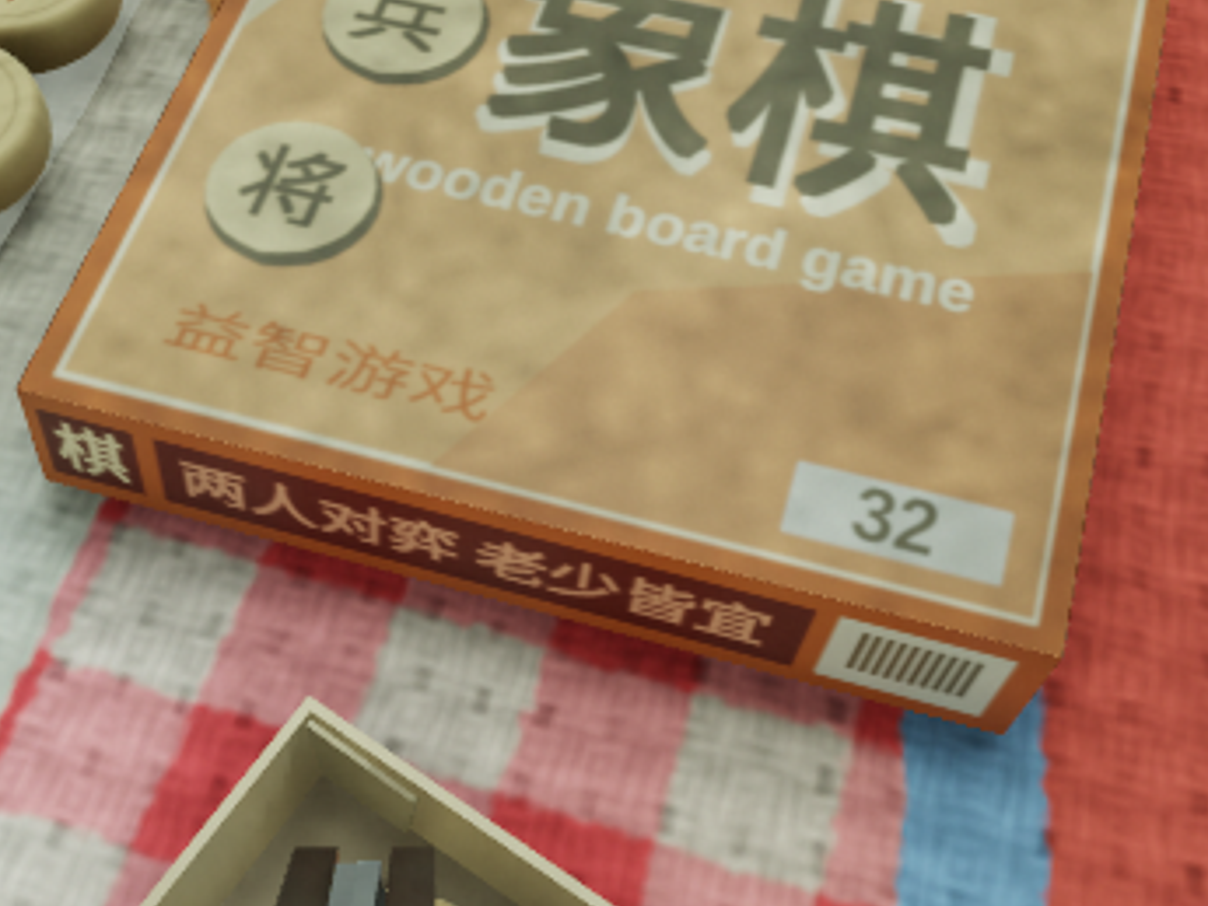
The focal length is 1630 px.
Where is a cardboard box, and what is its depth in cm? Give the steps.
Location: (737, 369)
Endpoints: (151, 137), (1116, 316)
Apparent size = sqrt((1116 - 151)^2 + (316 - 137)^2) = 981 px
True size ≈ 12.3 cm
Distance from the camera = focal length * true size / apparent size = 1630 * 12.3 / 981 = 20.4 cm
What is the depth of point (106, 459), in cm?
19.7
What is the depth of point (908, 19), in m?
0.22
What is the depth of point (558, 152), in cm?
20.9
